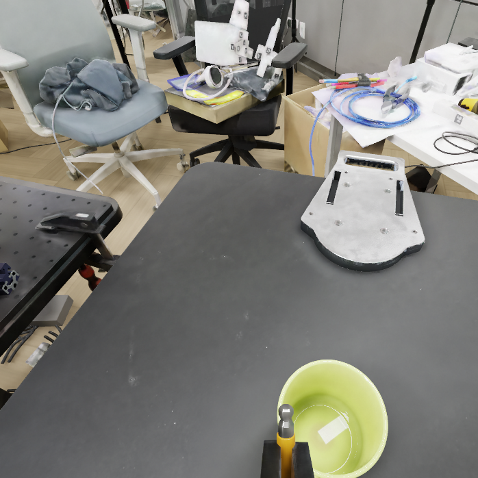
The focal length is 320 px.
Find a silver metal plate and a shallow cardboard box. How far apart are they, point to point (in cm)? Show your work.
Silver metal plate: pixel (340, 233), depth ≈ 48.1 cm
Shallow cardboard box: pixel (257, 87), depth ≈ 137.9 cm
Difference in the image plane ≈ 69.9 cm
Depth difference = 137.9 − 48.1 = 89.8 cm
Total distance = √(difference in the image plane² + depth difference²) = √(69.9² + 89.8²) = 113.8 cm
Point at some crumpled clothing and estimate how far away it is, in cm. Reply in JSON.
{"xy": [117, 79], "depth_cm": 136.6}
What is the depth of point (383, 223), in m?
0.494
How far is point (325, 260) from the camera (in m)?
0.472
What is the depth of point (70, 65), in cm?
136.7
